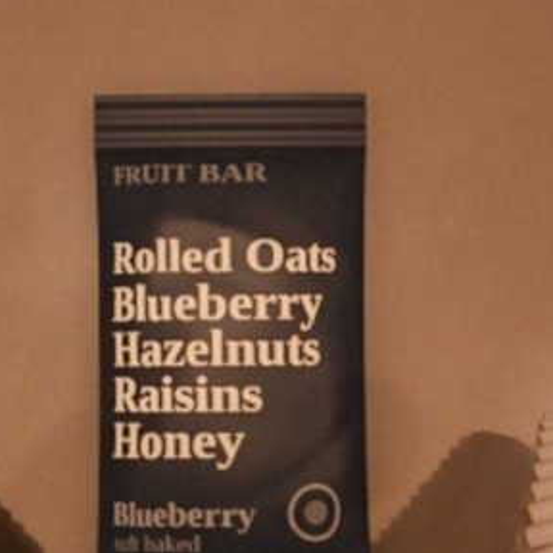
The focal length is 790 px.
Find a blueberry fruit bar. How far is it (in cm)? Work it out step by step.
Position in the image: (237, 348)
Endpoints: (97, 378), (364, 378)
Size in pixels = 364 − 97 = 267 px
True size ≈ 5.8 cm
Depth = focal length × true size ÷ size in pixels = 790 × 5.8 ÷ 267 = 17.2 cm
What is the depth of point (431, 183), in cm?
18.5
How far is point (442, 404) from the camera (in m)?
0.182
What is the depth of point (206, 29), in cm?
18.6
